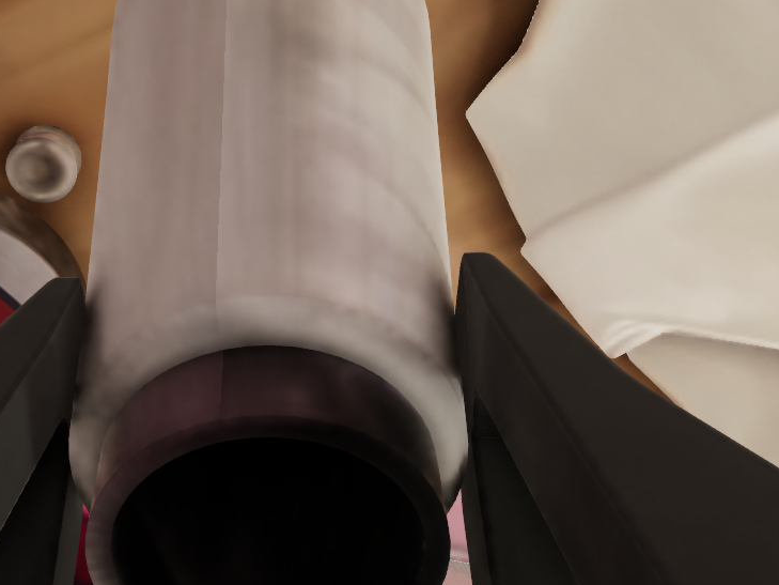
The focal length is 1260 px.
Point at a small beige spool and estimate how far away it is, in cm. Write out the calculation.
Location: (47, 173)
Opposite edges: (26, 198), (61, 129)
Apparent size = √((61 - 26)² + (198 - 129)²) = 77 px
Actual size ≈ 2.0 cm
Distance = focal length × actual size / apparent size = 1260 × 2.0 / 77 = 32.7 cm
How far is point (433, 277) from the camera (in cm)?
12.5
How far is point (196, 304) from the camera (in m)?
0.11
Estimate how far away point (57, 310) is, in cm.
11.5
